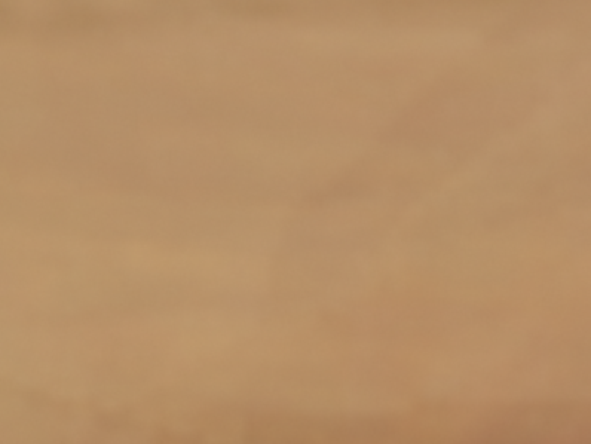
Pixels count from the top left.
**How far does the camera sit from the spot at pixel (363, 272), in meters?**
0.104 meters

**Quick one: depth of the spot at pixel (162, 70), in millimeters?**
92 millimeters

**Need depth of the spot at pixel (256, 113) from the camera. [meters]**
0.095 meters

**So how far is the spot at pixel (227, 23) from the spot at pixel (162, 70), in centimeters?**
2.1 centimeters

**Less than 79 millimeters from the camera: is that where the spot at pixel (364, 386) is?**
no

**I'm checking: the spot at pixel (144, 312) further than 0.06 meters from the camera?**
yes

